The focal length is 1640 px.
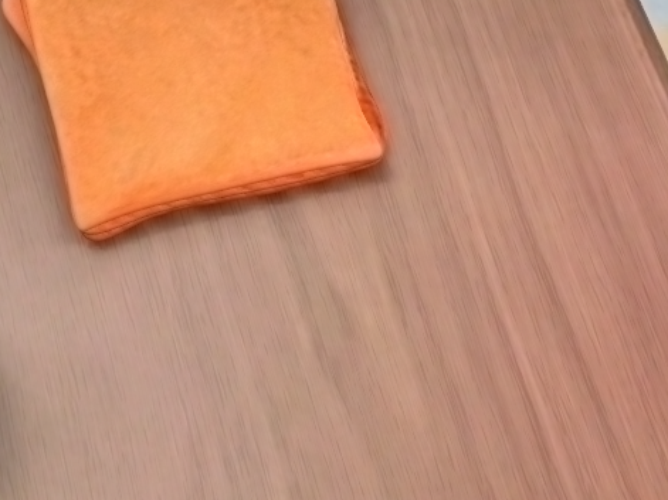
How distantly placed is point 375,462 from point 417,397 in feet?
0.085

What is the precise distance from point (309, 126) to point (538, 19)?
0.327 ft

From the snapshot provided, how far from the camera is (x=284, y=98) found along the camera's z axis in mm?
549

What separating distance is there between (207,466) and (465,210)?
12.3cm

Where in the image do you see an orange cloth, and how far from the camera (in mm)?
(203,98), 548 mm

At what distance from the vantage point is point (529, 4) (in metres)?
0.589

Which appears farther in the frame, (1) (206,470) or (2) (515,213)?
(2) (515,213)

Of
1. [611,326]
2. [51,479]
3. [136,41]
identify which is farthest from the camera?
[136,41]

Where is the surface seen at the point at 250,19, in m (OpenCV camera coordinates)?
(-0.028, -0.078, 0.565)

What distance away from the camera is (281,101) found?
0.548m

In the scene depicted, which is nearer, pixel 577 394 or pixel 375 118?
pixel 577 394

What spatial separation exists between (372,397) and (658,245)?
0.112m

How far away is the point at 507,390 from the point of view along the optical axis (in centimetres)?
51.0

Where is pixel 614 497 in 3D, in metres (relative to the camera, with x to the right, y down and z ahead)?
(0.085, 0.075, 0.492)

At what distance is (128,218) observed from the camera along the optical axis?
0.528 metres

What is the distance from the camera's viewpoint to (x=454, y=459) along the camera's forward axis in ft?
1.630

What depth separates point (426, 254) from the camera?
0.534 metres

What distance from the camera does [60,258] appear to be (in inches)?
20.78
